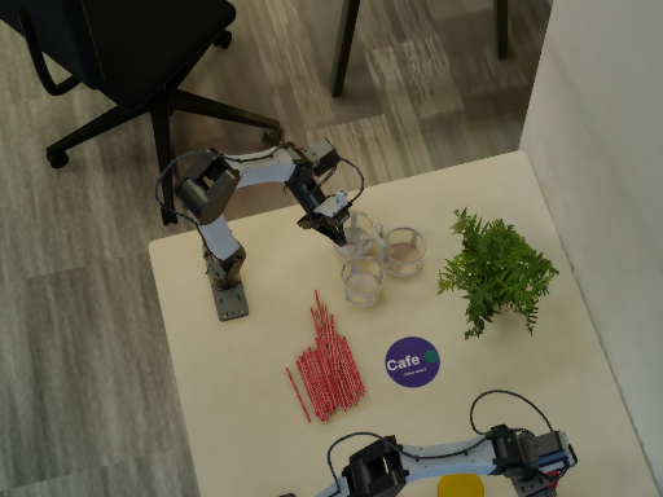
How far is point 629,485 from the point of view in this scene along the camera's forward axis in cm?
254.7

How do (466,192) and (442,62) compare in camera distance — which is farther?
(442,62)

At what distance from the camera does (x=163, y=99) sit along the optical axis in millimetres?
3678

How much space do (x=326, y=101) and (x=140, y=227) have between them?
2.307 feet

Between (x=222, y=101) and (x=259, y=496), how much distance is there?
163.1 centimetres

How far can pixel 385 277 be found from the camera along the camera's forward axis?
2.699m

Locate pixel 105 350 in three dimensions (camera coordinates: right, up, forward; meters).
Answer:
(-0.636, -0.286, 3.507)

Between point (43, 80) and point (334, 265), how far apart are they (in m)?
1.040

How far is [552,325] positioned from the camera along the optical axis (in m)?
2.718

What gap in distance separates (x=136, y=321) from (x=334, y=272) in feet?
3.087

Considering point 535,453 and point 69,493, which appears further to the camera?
point 69,493

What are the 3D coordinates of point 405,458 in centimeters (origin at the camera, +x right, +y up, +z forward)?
(13.1, -37.0, 219.0)

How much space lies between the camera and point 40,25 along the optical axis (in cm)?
309.3

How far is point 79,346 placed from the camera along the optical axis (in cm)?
351.2

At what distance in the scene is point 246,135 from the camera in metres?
3.822

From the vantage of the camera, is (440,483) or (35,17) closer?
(440,483)

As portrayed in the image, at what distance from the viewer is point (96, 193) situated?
3736mm
